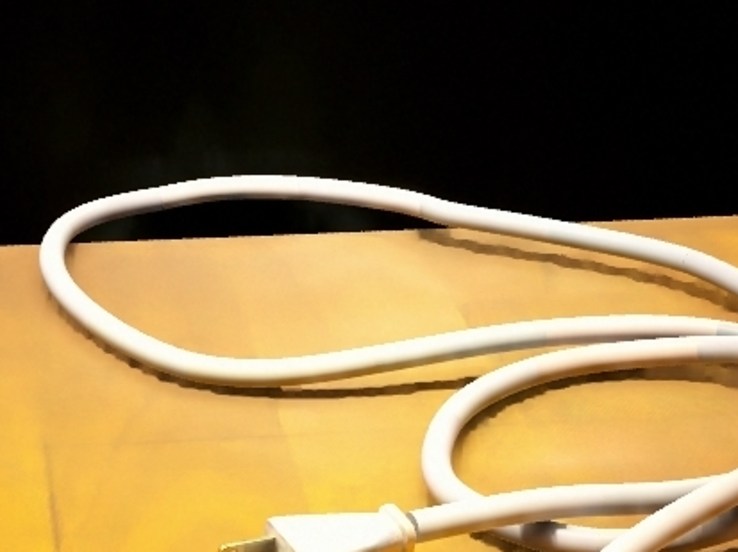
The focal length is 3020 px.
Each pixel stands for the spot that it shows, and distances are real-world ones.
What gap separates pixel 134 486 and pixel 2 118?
311 millimetres

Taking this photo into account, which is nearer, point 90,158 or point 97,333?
point 97,333

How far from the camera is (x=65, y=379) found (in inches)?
39.55

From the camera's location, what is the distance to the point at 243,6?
1193 mm

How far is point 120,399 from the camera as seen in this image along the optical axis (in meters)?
0.986

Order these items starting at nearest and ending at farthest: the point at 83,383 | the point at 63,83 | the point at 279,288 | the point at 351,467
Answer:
the point at 351,467
the point at 83,383
the point at 279,288
the point at 63,83

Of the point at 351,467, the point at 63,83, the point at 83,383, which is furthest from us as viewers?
the point at 63,83

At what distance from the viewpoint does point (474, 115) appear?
3.992ft

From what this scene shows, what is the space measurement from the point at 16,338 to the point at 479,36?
0.854ft

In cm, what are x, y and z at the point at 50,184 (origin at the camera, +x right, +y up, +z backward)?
(-12.6, 3.6, -119.5)

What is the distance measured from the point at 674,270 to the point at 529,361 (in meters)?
0.152

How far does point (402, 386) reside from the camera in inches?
39.31

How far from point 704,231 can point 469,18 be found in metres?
0.128

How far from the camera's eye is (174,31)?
1190mm

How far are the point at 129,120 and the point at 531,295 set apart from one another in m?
0.195

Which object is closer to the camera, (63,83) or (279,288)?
(279,288)

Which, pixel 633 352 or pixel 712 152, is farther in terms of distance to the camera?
pixel 712 152

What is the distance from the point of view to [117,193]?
3.941 feet

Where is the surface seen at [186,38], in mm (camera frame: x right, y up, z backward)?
(-72, 94, -1192)

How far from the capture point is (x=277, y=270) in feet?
3.695

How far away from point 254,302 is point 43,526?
0.226m

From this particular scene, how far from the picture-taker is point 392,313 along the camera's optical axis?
107.5 centimetres

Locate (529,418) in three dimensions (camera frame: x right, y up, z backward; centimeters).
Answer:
(5.1, -4.6, -96.8)
